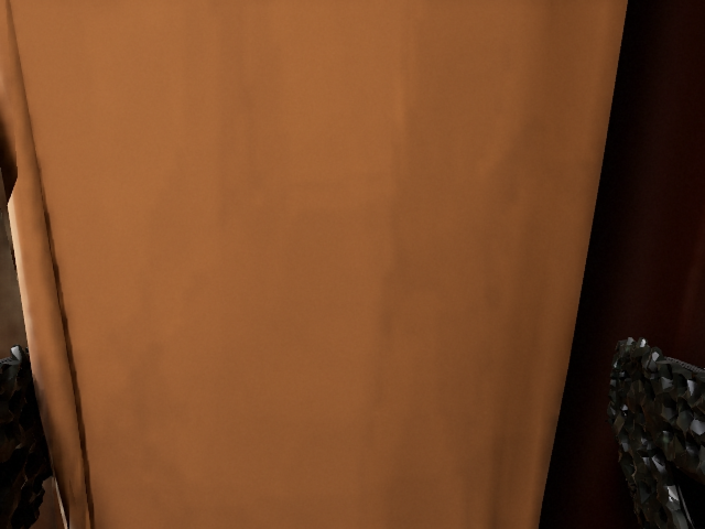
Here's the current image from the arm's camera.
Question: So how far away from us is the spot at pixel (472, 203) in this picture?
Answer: In camera coordinates, the spot at pixel (472, 203) has a depth of 4.2 inches.

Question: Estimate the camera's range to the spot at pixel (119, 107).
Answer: In camera coordinates, the spot at pixel (119, 107) has a depth of 3.8 inches.

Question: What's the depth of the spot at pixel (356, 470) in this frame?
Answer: The estimated depth of the spot at pixel (356, 470) from the camera is 4.8 inches.

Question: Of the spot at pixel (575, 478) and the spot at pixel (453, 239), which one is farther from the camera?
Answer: Of the spot at pixel (453, 239) and the spot at pixel (575, 478), the one sitting further away is the spot at pixel (575, 478).

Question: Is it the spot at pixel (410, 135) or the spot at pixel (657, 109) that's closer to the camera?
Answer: Of the spot at pixel (410, 135) and the spot at pixel (657, 109), the lower depth value goes to the spot at pixel (410, 135).

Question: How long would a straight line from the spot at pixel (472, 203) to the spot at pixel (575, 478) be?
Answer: Going straight from the spot at pixel (472, 203) to the spot at pixel (575, 478) covers 3.4 inches.

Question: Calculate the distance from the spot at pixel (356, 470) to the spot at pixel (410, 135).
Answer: The vector from the spot at pixel (356, 470) to the spot at pixel (410, 135) has a length of 2.1 inches.

